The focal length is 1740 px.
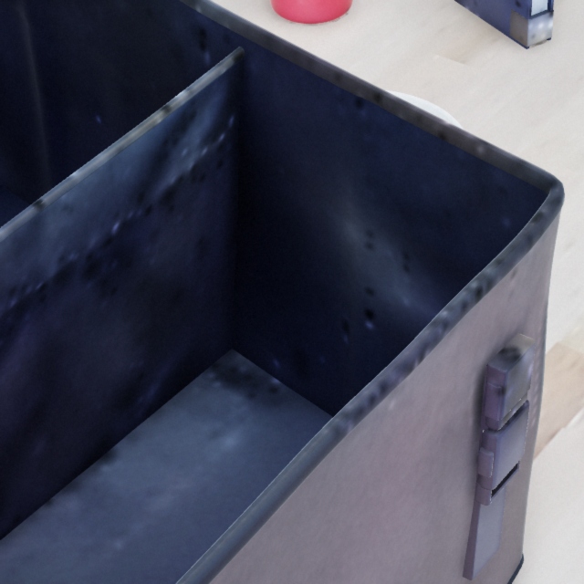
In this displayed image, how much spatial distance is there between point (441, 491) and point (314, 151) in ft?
0.529

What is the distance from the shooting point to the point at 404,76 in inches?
40.96

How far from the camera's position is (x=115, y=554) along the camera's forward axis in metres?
0.733

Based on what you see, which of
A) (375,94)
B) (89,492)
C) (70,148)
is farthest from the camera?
(70,148)

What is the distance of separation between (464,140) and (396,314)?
0.104 m

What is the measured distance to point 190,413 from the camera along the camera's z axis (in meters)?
0.797

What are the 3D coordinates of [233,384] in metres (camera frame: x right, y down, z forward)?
(-0.027, 0.043, 0.812)

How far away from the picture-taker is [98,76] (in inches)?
31.99

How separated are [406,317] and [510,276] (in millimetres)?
127

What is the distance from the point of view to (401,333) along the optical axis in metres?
0.724

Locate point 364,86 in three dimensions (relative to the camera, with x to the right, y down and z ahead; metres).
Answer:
(0.028, -0.079, 0.670)

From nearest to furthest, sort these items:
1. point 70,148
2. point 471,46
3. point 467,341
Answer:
point 467,341, point 70,148, point 471,46

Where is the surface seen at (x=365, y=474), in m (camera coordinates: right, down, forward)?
(0.024, 0.059, 0.558)

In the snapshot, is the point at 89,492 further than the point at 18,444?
Yes

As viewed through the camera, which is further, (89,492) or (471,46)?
(471,46)

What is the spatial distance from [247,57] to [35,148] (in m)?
0.213

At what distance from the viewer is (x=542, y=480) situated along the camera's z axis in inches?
30.74

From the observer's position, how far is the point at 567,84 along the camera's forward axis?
1028mm

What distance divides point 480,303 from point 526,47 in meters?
0.508

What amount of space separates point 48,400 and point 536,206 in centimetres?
22.0

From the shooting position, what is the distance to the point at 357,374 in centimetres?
75.6

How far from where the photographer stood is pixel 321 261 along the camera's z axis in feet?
2.434
